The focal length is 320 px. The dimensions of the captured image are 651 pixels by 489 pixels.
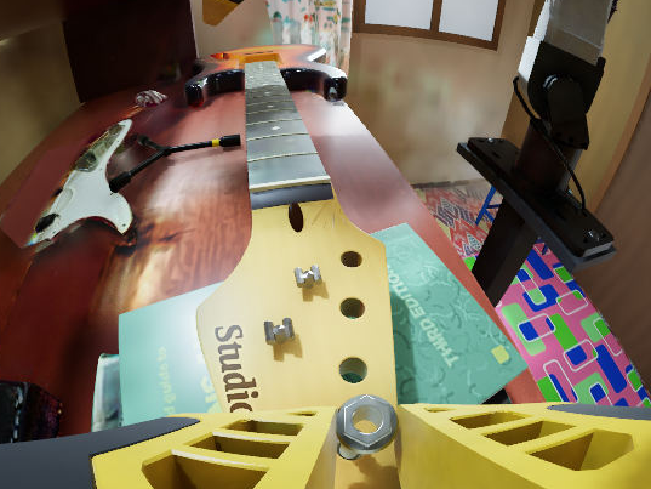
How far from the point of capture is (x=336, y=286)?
0.399ft

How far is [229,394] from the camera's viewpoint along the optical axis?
89 millimetres

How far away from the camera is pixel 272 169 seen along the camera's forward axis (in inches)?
6.62

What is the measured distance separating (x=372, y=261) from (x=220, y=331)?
0.067 metres

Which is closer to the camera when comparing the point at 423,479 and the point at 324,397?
the point at 423,479

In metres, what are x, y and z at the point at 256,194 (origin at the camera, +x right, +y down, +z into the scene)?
(-0.034, -0.024, 0.151)

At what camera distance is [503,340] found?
0.129 metres

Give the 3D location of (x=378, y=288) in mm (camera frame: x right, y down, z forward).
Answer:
(21, 17, 121)

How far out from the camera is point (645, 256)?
0.827 meters

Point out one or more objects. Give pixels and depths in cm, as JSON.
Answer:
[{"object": "white pickguard", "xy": [70, 193], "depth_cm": 26.6}, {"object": "silver hexagon bushing", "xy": [350, 414], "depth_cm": 6.0}]

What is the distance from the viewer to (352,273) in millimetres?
126

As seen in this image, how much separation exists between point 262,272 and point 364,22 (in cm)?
134.6

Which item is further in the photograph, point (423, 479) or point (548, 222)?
point (548, 222)

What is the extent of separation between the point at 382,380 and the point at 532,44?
0.291m

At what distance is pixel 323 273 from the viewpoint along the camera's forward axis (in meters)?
0.126

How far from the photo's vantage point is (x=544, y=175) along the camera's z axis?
243mm

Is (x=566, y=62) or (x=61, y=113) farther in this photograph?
(x=61, y=113)

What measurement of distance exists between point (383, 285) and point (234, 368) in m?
0.064
